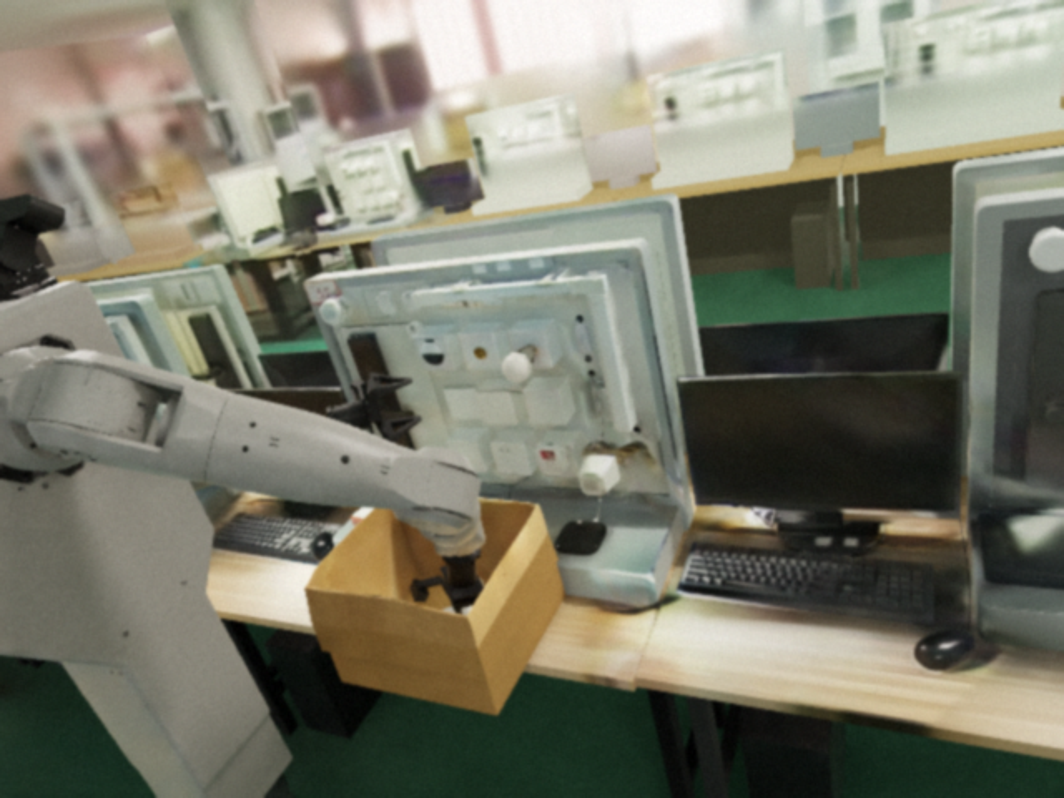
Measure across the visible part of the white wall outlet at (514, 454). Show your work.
Actual size ≈ 10.2 cm
Endpoints: (514, 431), (514, 475)
Size in the image = 475 - 431 = 44 px
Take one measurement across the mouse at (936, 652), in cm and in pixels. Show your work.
Actual size ≈ 10.4 cm
Endpoints: (917, 662), (972, 635)
Size in the image = sqrt((972 - 917)^2 + (662 - 635)^2) = 61 px
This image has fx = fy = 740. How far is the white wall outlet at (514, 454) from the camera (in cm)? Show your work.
Depth = focal length * actual size / size in the image = 740 * 10.2 / 44 = 171.5 cm
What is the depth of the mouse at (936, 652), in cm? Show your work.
Depth = focal length * actual size / size in the image = 740 * 10.4 / 61 = 126.2 cm
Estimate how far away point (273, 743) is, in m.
1.275
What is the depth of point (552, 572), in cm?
150.0
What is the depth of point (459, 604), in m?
1.456
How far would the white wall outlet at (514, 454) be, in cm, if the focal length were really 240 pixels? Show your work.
Depth = focal length * actual size / size in the image = 240 * 10.2 / 44 = 55.6 cm
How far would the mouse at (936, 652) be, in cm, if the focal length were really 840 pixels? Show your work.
Depth = focal length * actual size / size in the image = 840 * 10.4 / 61 = 143.2 cm
